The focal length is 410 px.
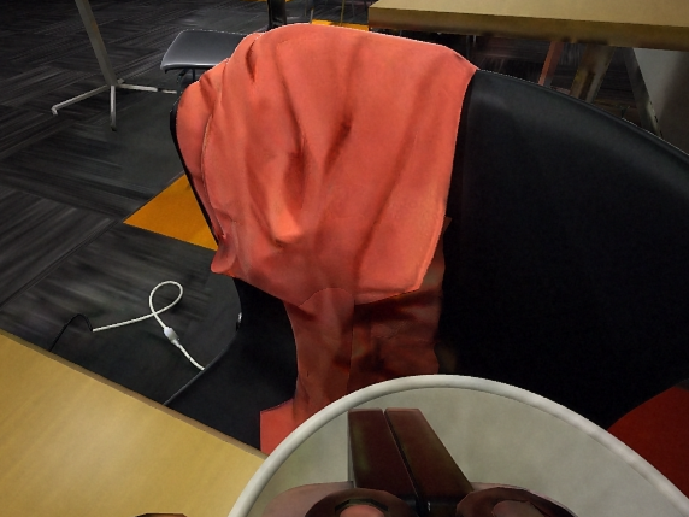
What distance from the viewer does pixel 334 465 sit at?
0.099m

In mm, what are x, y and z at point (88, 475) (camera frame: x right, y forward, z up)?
(-115, 180, -97)

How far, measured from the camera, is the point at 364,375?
0.464 meters

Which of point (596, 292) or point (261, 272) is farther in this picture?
point (261, 272)

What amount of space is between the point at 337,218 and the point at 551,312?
7.40 inches

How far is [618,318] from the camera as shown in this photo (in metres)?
0.293

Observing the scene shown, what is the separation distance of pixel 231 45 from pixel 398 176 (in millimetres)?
1592

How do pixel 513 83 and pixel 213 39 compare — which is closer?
pixel 513 83

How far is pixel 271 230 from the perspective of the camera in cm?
34.6

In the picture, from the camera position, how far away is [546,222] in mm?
311

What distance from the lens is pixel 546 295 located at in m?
0.334

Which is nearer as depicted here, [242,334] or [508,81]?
[508,81]

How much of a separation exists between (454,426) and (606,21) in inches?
34.16

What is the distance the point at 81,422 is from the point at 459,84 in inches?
12.53

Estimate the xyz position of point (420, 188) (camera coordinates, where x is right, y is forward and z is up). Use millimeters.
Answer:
(58, 314, 53)

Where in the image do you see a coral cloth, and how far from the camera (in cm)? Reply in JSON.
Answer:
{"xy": [358, 217], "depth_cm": 32.2}

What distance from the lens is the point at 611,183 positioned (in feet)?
0.890

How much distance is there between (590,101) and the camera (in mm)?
1209
